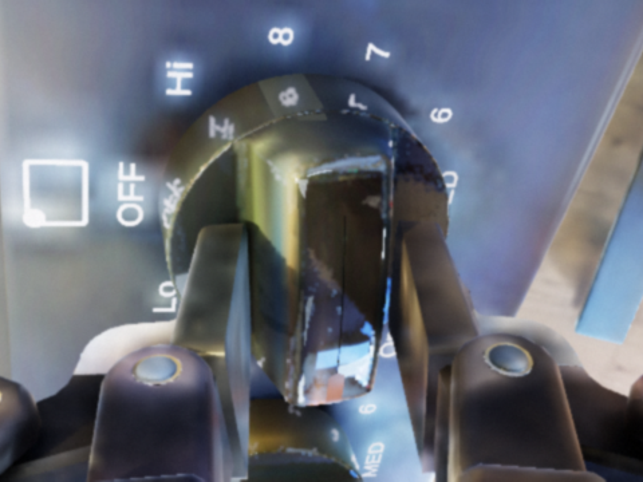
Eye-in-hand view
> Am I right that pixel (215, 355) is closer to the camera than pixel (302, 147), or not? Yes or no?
yes
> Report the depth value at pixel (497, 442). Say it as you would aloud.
seventy-nine millimetres
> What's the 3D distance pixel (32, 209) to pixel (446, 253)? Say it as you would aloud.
seventy-three millimetres
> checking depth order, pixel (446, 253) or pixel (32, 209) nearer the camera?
pixel (446, 253)
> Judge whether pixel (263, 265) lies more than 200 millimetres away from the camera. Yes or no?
no
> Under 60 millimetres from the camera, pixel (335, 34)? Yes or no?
no
